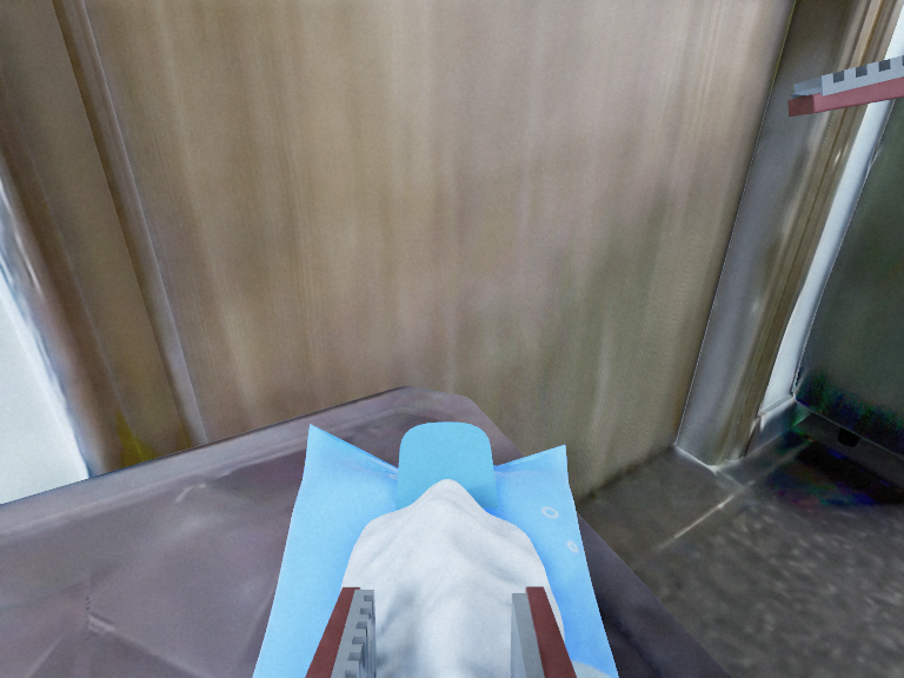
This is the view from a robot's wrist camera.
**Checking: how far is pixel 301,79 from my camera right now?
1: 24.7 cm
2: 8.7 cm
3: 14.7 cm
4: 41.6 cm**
4

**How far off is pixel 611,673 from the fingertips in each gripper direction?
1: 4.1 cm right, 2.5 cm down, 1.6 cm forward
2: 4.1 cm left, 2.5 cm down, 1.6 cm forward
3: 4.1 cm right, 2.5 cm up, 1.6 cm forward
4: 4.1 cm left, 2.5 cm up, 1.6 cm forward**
1

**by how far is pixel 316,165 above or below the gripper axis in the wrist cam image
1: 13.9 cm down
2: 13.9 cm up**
2

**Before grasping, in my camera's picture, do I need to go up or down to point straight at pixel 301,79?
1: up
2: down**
1

